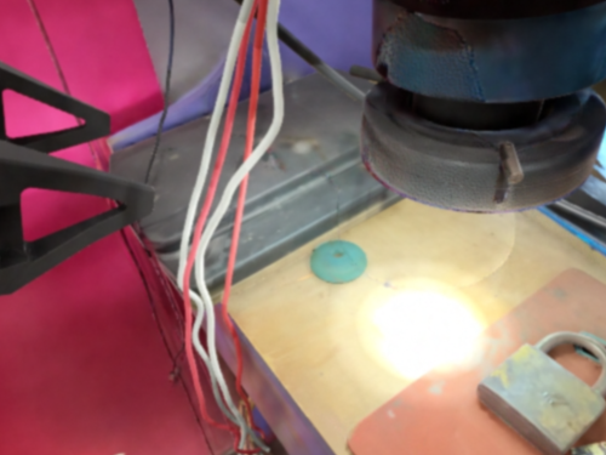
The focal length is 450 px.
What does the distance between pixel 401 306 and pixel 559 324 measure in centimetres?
9.3

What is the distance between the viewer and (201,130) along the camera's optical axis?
422 millimetres

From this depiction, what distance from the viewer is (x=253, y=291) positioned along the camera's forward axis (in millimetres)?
319

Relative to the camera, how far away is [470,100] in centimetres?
14.4

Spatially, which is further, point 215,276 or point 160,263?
point 160,263

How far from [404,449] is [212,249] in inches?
7.13

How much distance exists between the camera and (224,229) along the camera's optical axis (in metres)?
0.336

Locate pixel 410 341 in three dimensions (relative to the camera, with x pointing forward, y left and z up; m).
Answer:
(0.280, -0.066, -0.071)

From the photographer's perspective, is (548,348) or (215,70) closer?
(548,348)

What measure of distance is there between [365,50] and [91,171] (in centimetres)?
43.1

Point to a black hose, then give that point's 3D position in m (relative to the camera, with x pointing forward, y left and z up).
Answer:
(298, 45), at (0.255, 0.003, 0.101)

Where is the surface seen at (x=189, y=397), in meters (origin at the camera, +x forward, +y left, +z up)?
(0.726, 0.186, -0.278)

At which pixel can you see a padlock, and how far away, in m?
(530,410), 0.221 m

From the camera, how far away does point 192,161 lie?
15.10 inches

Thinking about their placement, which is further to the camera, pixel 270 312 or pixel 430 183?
pixel 270 312

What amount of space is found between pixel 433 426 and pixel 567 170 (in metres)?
0.150

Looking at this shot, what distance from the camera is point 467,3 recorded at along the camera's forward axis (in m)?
0.121

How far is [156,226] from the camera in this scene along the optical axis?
0.330m

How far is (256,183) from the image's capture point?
14.13 inches
